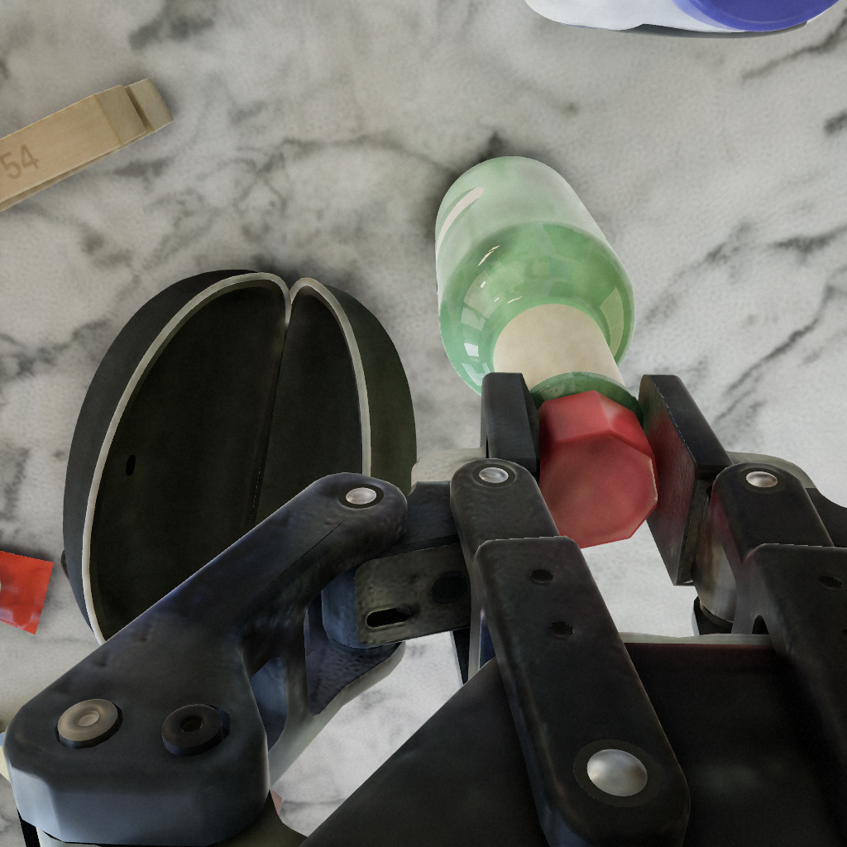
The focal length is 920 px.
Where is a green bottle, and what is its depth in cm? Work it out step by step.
Pixel: (490, 230)
Edge pixels: (438, 302), (633, 289)
Span in the image = √((633 - 438)² + (302 - 289)²) = 195 px
Physical span ≈ 4.7 cm
Distance = focal length × physical span / span in the image = 920 × 4.7 / 195 = 22.2 cm
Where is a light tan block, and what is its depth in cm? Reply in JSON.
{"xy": [31, 168], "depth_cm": 25.7}
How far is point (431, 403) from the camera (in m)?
0.342
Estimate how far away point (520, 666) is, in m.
0.086
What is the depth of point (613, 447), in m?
0.150
